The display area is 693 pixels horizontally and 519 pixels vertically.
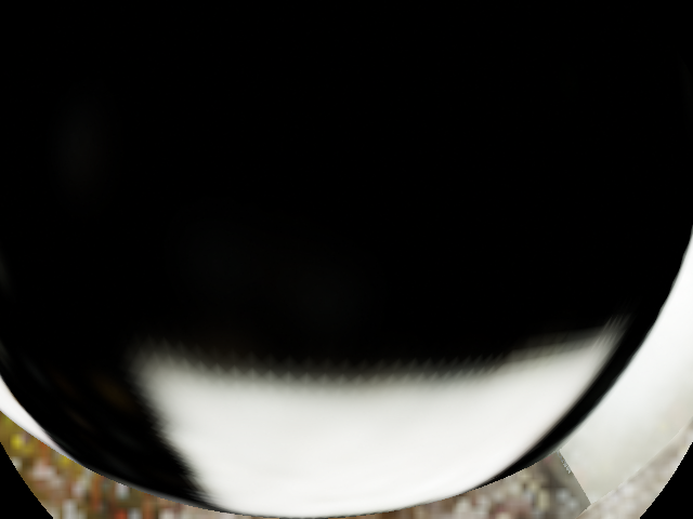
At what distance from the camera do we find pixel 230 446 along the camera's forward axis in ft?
1.125

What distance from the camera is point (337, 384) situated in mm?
294

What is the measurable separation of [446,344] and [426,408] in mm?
135

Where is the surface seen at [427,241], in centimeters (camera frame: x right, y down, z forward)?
(7.1, -1.6, 23.1)

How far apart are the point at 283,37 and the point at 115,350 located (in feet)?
1.255

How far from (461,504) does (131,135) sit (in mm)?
1410

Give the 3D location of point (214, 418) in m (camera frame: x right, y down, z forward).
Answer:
(-0.187, 0.227, 0.306)

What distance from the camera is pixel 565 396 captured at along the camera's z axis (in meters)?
0.481

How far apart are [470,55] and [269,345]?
1.082 feet

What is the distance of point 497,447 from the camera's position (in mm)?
522

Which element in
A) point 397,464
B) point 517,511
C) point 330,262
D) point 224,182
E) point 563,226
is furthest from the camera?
point 517,511

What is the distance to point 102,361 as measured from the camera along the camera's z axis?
24.4 cm

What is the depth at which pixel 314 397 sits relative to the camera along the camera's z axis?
30.1cm

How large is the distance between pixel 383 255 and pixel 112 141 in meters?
0.263

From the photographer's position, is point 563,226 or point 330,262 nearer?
point 330,262

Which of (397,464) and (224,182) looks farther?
(397,464)

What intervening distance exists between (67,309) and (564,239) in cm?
63.0

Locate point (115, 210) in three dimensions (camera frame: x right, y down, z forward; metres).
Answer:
(-0.208, -0.044, 0.177)

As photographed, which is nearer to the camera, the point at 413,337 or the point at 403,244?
the point at 403,244

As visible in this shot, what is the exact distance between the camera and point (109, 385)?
26.4 cm

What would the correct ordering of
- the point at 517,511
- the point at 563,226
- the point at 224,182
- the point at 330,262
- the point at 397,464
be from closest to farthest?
the point at 224,182 < the point at 330,262 < the point at 563,226 < the point at 397,464 < the point at 517,511

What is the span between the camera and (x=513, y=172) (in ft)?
0.698

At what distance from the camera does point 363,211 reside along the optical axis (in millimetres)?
212
